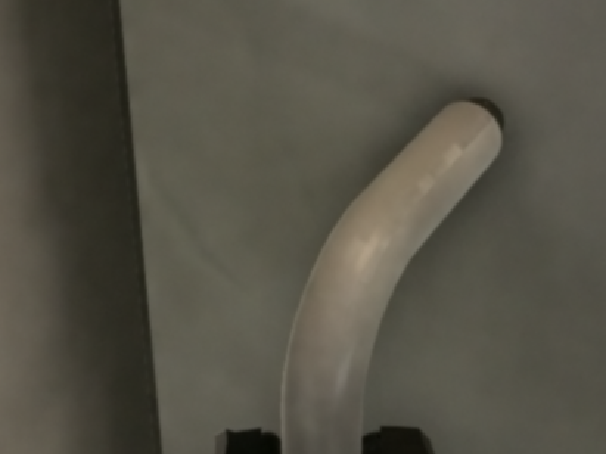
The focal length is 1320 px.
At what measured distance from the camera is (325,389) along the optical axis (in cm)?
9.3

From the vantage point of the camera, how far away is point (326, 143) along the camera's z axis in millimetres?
122

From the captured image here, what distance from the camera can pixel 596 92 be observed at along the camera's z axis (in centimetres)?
10.6

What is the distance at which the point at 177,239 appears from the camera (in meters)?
0.139

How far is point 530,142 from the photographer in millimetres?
111

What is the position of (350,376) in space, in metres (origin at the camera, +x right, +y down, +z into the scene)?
(0.003, 0.011, 0.093)

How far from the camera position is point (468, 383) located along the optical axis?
128 millimetres

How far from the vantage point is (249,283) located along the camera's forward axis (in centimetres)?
13.6

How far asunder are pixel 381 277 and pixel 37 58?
7.4cm

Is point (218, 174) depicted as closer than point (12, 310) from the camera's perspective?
Yes

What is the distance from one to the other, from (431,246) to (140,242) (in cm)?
6.8

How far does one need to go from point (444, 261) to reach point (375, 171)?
0.035 ft

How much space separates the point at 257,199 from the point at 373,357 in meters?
0.020

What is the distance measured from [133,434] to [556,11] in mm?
114

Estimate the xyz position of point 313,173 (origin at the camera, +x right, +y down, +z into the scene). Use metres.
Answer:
(0.001, -0.005, 0.125)

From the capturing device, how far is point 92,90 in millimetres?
164

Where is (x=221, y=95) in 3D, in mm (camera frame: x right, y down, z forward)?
(-8, -13, 126)

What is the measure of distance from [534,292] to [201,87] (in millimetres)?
37

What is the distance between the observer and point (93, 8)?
16.0 centimetres
